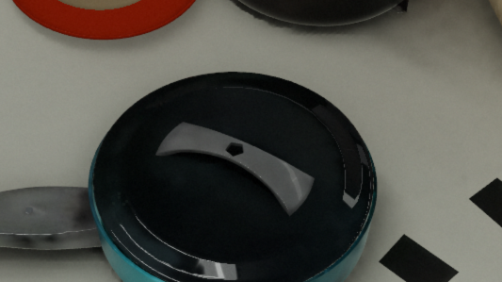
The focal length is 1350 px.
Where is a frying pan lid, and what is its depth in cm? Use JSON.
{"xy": [164, 192], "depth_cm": 52.3}
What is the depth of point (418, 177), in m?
0.578
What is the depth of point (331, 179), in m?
0.528
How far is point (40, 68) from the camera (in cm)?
60.9
